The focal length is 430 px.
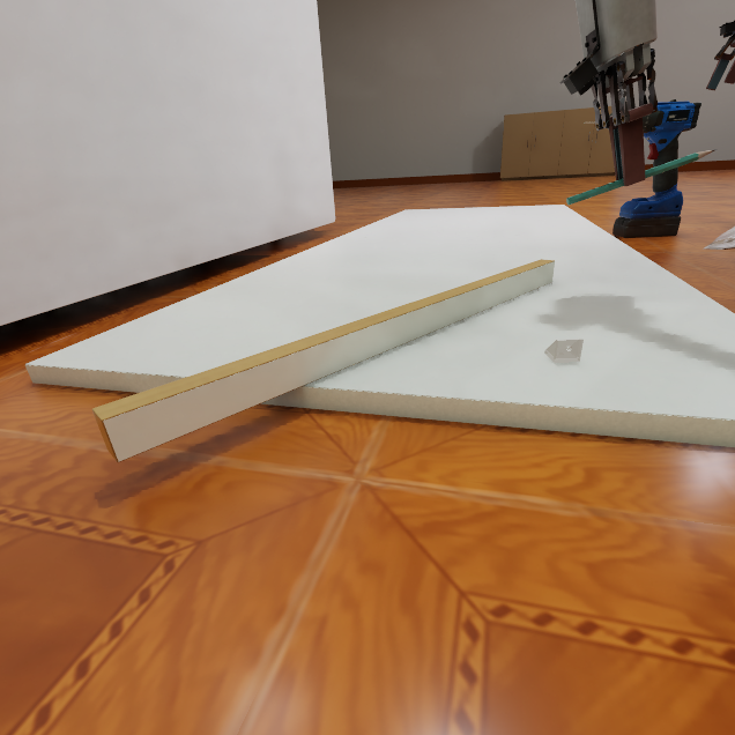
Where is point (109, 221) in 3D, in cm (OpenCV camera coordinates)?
(-37.3, -21.0, 64.4)

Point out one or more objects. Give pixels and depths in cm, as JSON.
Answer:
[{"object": "blue power drill", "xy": [651, 212], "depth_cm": 101.2}, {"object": "beige wooden strip", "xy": [208, 394], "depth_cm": 28.7}]

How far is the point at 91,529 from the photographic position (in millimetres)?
236

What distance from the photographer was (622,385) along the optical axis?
30.9 cm

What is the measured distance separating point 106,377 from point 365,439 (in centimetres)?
25.9

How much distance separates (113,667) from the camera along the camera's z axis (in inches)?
6.49

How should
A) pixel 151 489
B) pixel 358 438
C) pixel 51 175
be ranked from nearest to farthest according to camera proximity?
pixel 151 489 < pixel 358 438 < pixel 51 175

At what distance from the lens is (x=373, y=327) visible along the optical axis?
37.8 centimetres

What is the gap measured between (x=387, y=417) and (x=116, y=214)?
570mm

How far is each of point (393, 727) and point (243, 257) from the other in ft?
3.559

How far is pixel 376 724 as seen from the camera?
0.460ft

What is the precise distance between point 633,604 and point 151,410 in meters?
0.269

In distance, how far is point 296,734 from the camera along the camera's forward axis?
13.9cm

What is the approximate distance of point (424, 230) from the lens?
1.235 metres

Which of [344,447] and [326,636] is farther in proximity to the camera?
[344,447]

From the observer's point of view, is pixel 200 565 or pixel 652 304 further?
pixel 652 304

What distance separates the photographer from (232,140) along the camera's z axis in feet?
3.019

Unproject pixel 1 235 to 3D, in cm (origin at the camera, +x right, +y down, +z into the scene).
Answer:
(-41.6, -15.0, 50.9)
